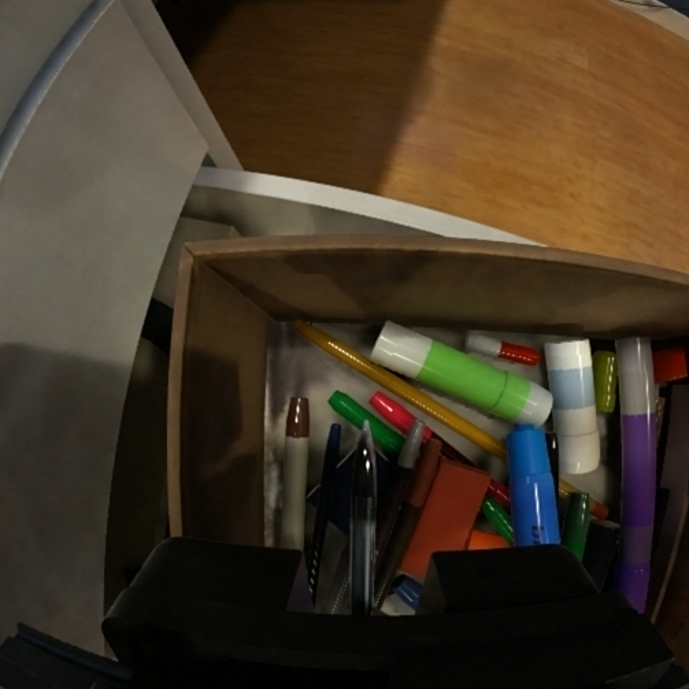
- Work out how far the brown writing implement located at (419,486) is from the camera's viewpoint.
A: 25.6 cm B: 15.0 cm
- B: 15.0 cm
- Camera-to-red eraser located at (454,510) range?
A: 22.6 cm B: 53.2 cm C: 14.8 cm D: 34.7 cm
- C: 14.8 cm
- I want to know how far the purple marker located at (634,503) is from the camera.
A: 53.0 cm B: 33.4 cm C: 13.3 cm D: 21.1 cm
- C: 13.3 cm
- Between the thin dark blue pen located at (329,467) and the green glue stick located at (407,344), what's the distance?
A: 2.8 cm B: 24.9 cm C: 5.7 cm D: 11.9 cm
- C: 5.7 cm
- i need the depth for the green glue stick located at (407,344)
A: 15.6 cm B: 8.2 cm
- A: 15.6 cm
- What's the range from the camera to the white glue stick located at (577,456)?
A: 24.1 cm B: 5.2 cm C: 8.6 cm D: 14.4 cm
- D: 14.4 cm
- Could you estimate how much farther the point at (293,186) is from the camera than the point at (119,348)?
A: 38.8 cm B: 4.0 cm C: 8.5 cm D: 18.2 cm
- B: 4.0 cm
